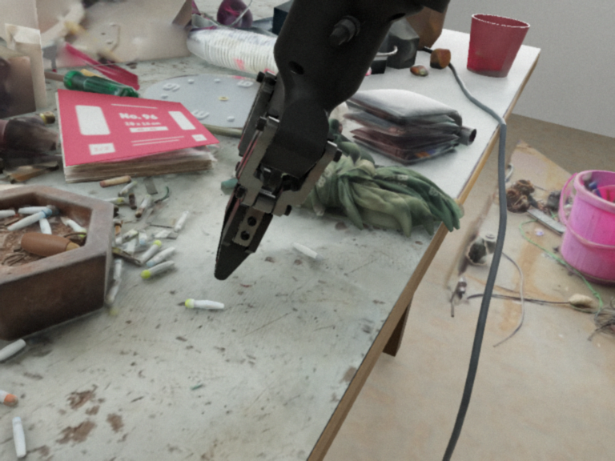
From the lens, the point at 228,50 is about 0.811 meters away.
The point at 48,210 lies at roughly 0.388 meters from the camera.
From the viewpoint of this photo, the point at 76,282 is 0.344 meters away.
